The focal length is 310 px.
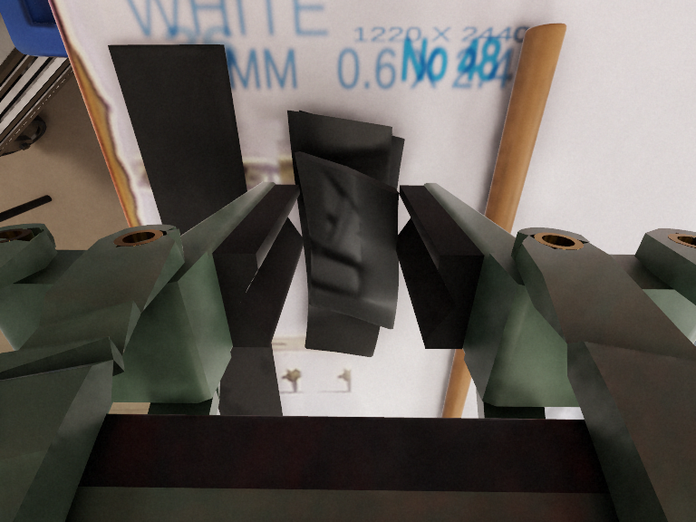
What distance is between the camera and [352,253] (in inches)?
4.42

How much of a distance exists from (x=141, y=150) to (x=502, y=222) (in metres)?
0.14

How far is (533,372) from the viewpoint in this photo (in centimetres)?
4.8

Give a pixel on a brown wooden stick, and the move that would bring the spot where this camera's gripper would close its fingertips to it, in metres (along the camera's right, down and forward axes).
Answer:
(531, 100), offset (0.058, -0.037, -0.003)

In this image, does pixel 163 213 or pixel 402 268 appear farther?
pixel 163 213

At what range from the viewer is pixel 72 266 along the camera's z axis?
0.04 metres

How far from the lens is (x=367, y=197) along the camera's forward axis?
0.09 m

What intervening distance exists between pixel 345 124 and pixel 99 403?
3.93 inches

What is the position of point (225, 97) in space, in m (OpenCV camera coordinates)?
(-0.042, -0.055, 0.103)

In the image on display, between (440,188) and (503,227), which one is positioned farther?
(503,227)

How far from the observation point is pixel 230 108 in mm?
105

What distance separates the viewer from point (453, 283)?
2.15 inches

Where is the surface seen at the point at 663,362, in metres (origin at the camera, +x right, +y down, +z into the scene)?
(0.024, 0.008, 0.023)

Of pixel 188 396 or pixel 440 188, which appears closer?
pixel 188 396

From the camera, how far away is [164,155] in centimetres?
11.2

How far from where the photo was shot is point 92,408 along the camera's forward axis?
22 mm

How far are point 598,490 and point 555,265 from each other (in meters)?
0.02

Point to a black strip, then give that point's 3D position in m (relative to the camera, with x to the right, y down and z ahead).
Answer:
(191, 180), at (-0.059, -0.030, 0.116)

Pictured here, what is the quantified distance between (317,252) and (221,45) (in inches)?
2.90
